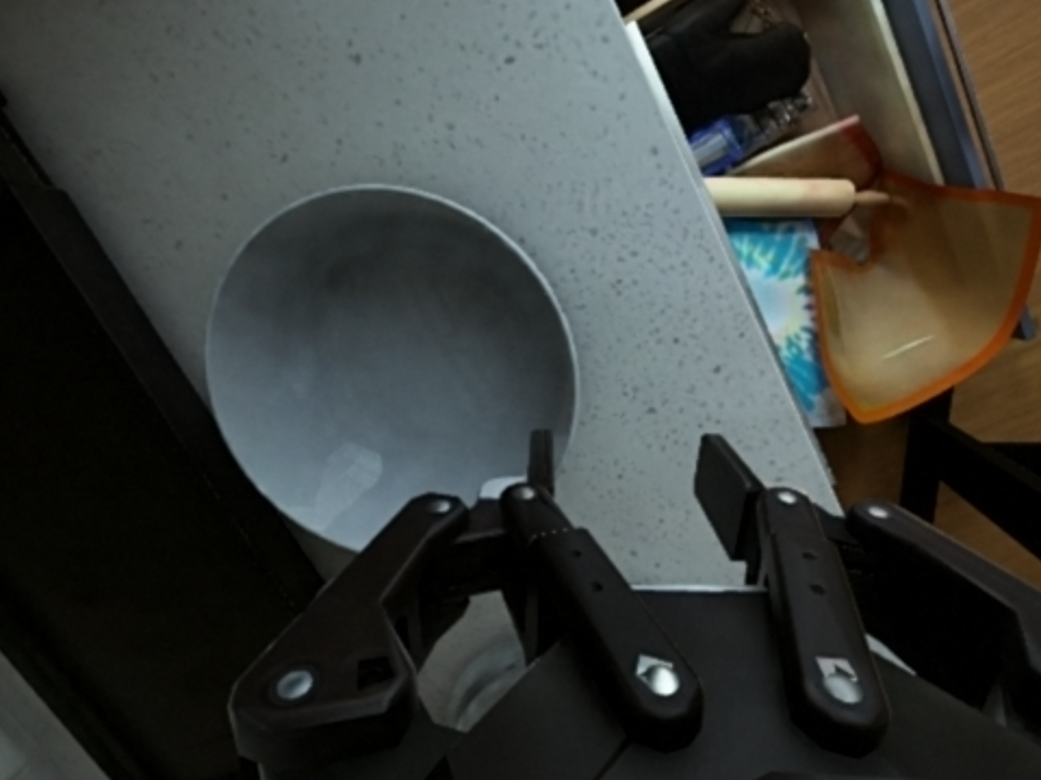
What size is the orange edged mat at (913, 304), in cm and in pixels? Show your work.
Actual span ≈ 33.6 cm
Opposite edges: (893, 415), (936, 184)
Span in the image = √((936 − 893)² + (415 − 184)²) = 235 px
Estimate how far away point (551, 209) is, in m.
0.28
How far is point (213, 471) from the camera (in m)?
0.32
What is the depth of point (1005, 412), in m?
1.17
